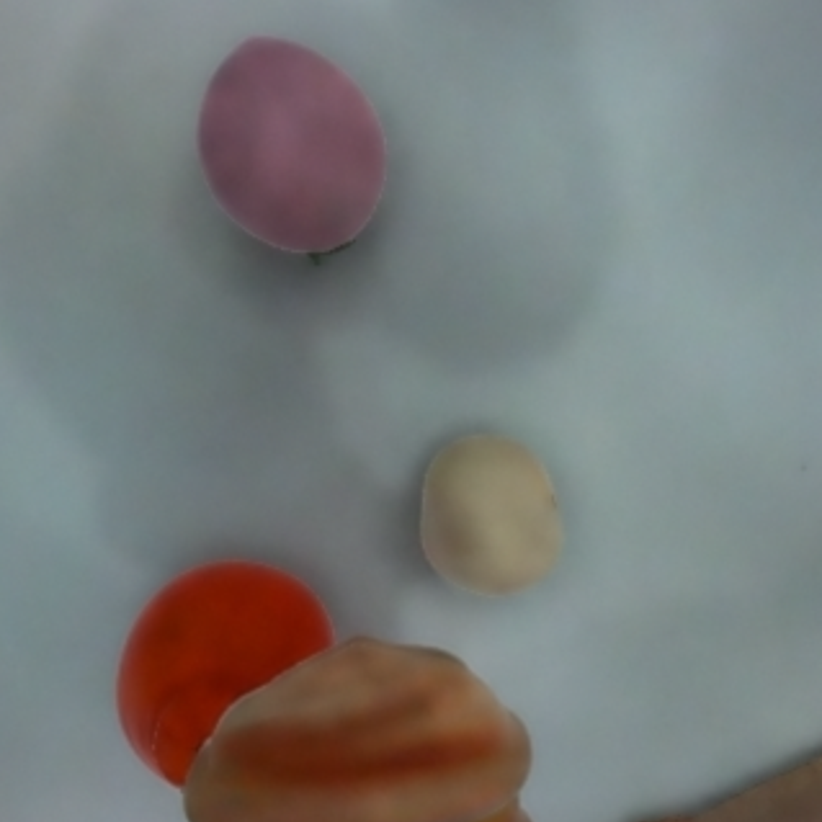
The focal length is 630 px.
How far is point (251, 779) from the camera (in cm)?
9.7
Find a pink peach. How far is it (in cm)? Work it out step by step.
Location: (289, 166)
Edge pixels: (248, 231), (333, 62)
Size in the image = √((333 - 248)² + (231 - 62)²) = 189 px
Actual size ≈ 6.1 cm
Depth = focal length · actual size / size in the image = 630 · 6.1 / 189 = 20.3 cm
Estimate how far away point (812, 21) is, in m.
0.245
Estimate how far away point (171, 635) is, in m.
0.219
